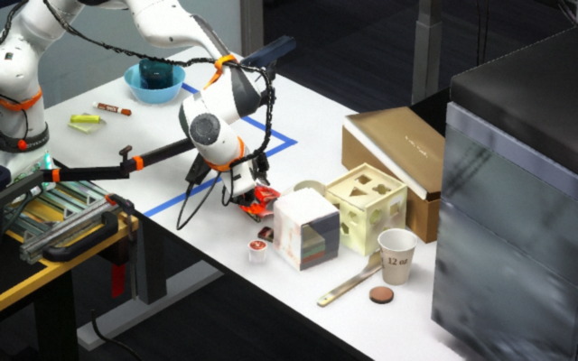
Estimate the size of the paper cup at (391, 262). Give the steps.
Actual size ≈ 12.9 cm
Edges: (386, 283), (400, 229)
Apparent size = √((400 - 386)² + (283 - 229)²) = 56 px
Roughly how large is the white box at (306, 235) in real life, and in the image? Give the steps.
Actual size ≈ 19.7 cm
Edges: (306, 187), (306, 269)
Apparent size = 269 - 187 = 82 px
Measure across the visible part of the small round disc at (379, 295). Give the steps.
Actual size ≈ 5.4 cm
Edges: (369, 295), (393, 295)
Apparent size = 393 - 369 = 24 px
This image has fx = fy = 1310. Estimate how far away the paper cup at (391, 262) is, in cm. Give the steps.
Depth = focal length · actual size / apparent size = 1310 · 12.9 / 56 = 301.8 cm
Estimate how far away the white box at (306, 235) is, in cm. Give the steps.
Depth = focal length · actual size / apparent size = 1310 · 19.7 / 82 = 314.7 cm
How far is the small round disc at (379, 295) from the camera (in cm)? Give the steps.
Depth = focal length · actual size / apparent size = 1310 · 5.4 / 24 = 294.8 cm
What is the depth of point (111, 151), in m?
3.54
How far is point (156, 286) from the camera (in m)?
4.14
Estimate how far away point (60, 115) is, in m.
3.70
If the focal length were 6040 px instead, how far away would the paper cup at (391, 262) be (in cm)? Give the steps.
Depth = focal length · actual size / apparent size = 6040 · 12.9 / 56 = 1391.4 cm
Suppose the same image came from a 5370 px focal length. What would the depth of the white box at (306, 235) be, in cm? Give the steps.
Depth = focal length · actual size / apparent size = 5370 · 19.7 / 82 = 1290.1 cm
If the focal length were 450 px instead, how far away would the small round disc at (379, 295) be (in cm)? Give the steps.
Depth = focal length · actual size / apparent size = 450 · 5.4 / 24 = 101.2 cm
